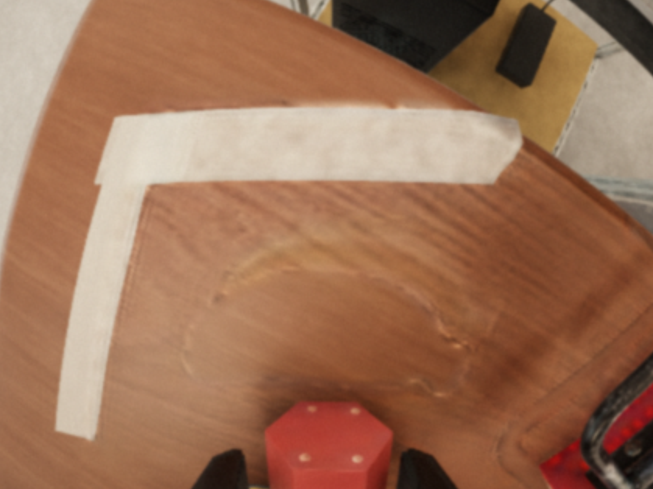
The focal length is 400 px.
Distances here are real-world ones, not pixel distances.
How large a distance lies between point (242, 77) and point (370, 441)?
0.12m

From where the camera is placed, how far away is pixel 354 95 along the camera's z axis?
0.12 m

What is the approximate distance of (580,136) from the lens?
757mm

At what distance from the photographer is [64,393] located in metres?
0.14

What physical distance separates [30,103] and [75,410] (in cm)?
95.6

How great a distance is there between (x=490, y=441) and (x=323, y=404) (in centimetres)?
7.3

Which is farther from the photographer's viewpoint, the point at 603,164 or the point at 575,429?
the point at 603,164

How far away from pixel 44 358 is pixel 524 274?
195 millimetres

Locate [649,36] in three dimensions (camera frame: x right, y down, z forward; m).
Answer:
(0.161, -0.099, 0.134)

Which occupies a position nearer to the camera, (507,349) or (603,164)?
(507,349)

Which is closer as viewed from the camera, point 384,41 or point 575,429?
point 575,429

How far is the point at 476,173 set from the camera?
0.12 metres

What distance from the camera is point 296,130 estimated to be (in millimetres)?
120

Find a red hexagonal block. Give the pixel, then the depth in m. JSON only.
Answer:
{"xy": [304, 463], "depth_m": 0.106}

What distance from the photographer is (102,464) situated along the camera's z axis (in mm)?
151

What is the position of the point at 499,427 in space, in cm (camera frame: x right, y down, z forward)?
(7.0, 7.6, 14.2)

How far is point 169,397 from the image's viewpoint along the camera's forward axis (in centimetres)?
14.1

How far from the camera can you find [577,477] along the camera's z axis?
127 mm
